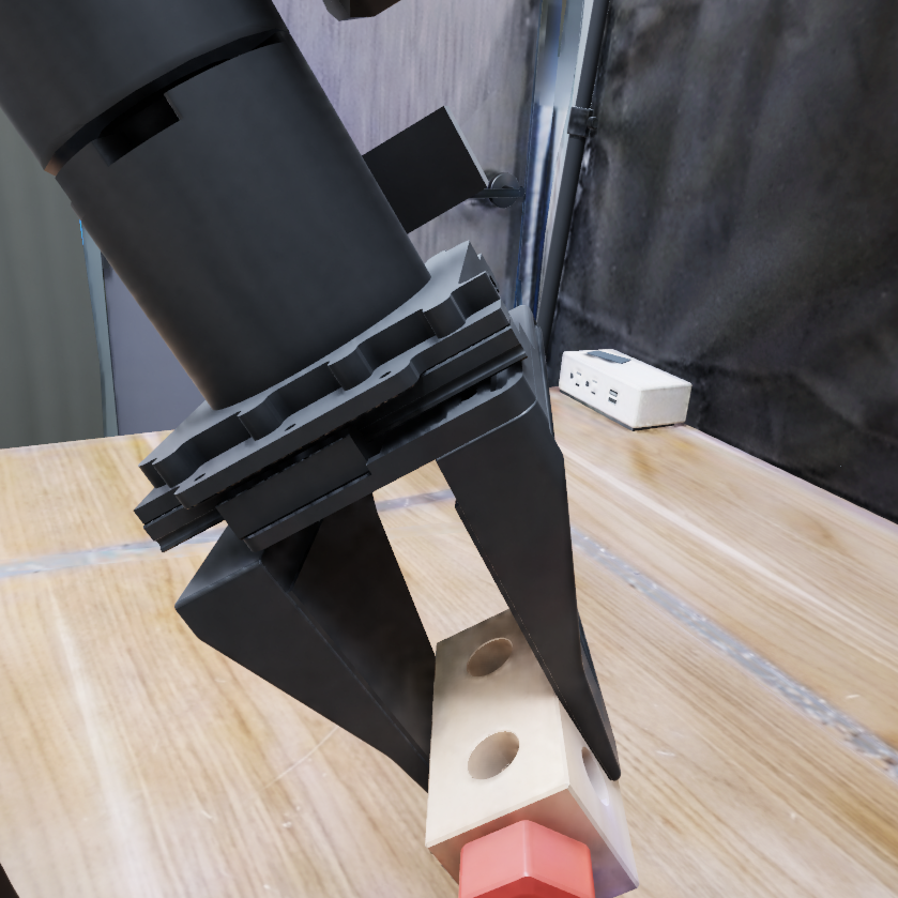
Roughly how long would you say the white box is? It comes to about 15 cm.
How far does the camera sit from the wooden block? 18 cm from the camera.
